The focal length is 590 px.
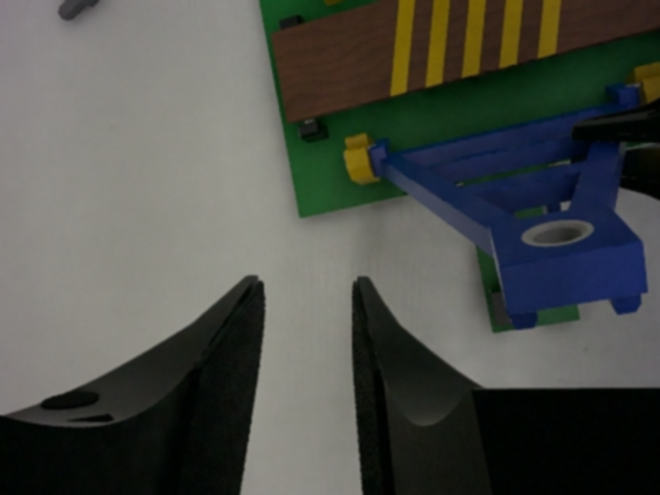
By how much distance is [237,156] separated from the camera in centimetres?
38.6

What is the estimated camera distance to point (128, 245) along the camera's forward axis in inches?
16.04

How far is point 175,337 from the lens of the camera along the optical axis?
10.2 centimetres

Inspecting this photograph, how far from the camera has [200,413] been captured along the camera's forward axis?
0.09 m

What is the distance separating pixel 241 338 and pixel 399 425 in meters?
0.06

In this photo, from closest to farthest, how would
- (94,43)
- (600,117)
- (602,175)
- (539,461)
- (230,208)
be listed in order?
(539,461) < (602,175) < (600,117) < (230,208) < (94,43)

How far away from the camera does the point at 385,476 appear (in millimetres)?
78

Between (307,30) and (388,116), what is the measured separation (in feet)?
0.22

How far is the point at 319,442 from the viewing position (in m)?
0.37

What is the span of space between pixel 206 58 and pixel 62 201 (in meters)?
0.14

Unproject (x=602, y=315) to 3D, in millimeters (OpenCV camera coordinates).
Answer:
(154, 38, 330)

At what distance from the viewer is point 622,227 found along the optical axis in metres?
0.15

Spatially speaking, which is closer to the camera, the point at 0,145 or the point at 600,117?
the point at 600,117

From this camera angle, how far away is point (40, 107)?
1.392 feet

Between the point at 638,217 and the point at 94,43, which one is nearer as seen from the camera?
the point at 638,217

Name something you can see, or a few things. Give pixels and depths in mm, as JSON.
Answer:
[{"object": "trestle", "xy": [571, 266], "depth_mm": 145}]

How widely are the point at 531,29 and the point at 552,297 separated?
21.3 cm

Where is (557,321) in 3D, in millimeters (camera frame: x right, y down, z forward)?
(127, 41, 328)
